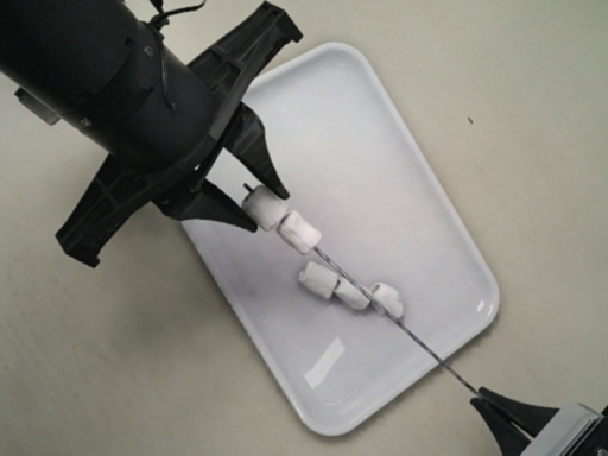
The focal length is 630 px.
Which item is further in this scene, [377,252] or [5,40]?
[377,252]

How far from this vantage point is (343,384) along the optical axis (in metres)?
0.47

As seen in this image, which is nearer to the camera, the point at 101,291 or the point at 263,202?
the point at 263,202

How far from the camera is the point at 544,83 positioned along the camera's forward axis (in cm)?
55.8

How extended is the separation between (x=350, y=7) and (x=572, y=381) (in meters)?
0.36

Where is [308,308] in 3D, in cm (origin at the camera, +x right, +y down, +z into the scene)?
(0.3, 5.9, 46.4)

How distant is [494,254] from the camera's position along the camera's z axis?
0.52 metres

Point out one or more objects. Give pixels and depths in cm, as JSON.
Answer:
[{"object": "hollow cylinder", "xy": [266, 217], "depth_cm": 37.3}]

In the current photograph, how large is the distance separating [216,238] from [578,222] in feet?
1.05

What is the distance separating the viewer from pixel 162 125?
0.29 metres

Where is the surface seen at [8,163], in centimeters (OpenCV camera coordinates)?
(-19.9, -4.4, 42.2)

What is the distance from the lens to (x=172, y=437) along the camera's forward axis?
43.2cm

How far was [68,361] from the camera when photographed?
0.42 meters

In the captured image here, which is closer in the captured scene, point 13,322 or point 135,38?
point 135,38

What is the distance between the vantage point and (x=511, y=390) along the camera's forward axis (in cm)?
51.2

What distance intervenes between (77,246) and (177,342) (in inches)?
5.71

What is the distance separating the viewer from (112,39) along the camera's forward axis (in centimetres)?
25.6
